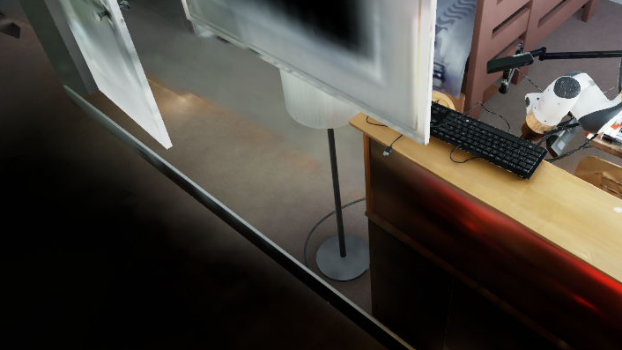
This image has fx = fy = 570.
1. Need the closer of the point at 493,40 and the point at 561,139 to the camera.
The point at 561,139
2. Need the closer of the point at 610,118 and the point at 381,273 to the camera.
The point at 610,118
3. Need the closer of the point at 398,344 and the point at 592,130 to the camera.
The point at 592,130
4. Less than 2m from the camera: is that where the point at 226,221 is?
No
